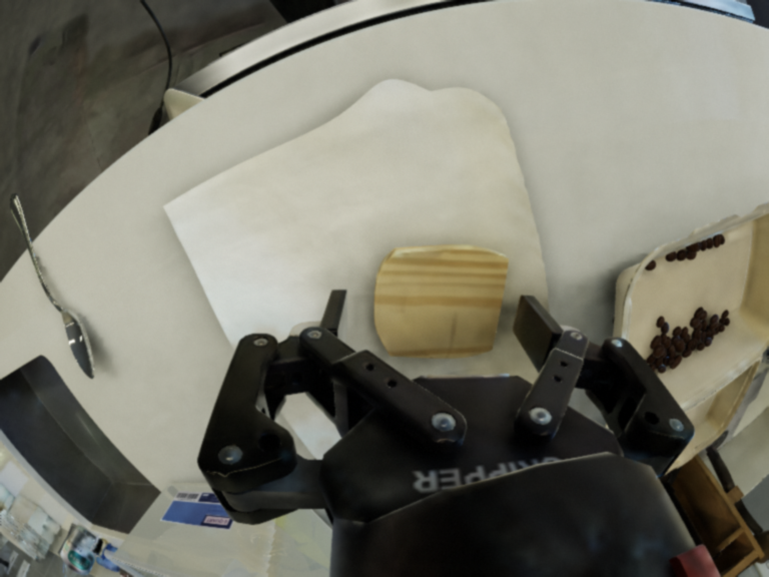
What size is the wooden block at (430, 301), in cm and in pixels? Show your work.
Actual size ≈ 6.7 cm
Endpoints: (374, 301), (502, 301)
Size in the image = 502 - 374 = 128 px
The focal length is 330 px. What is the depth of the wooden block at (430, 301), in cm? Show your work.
Depth = focal length * actual size / size in the image = 330 * 6.7 / 128 = 17.3 cm
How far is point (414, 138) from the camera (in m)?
0.144
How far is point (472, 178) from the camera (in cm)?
15.1
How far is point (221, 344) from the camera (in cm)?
19.1
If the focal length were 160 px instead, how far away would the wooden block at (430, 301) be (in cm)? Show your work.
Depth = focal length * actual size / size in the image = 160 * 6.7 / 128 = 8.4 cm
